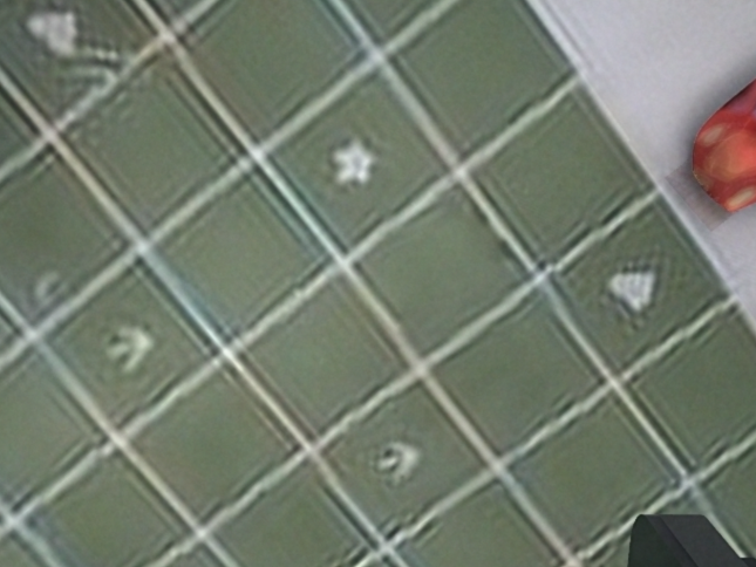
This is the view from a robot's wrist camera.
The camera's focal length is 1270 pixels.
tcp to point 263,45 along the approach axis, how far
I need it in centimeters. 28.8 centimeters
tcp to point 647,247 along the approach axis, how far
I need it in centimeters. 29.3 centimeters
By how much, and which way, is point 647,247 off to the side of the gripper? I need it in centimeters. right: 12.9 centimeters
